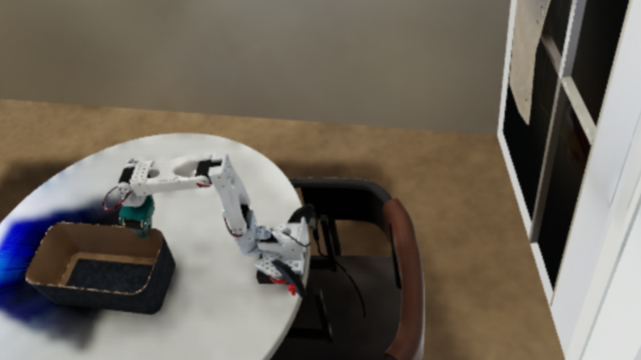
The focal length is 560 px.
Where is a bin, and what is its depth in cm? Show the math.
Location: (107, 257)
Edge pixels: (32, 258), (172, 274)
Apparent size = sqrt((172 - 32)^2 + (274 - 258)^2) = 141 px
Physical size: about 26.7 cm
Distance = focal length * physical size / apparent size = 560 * 26.7 / 141 = 106.0 cm
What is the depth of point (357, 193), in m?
1.186
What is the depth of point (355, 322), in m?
1.221
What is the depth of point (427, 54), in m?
1.980
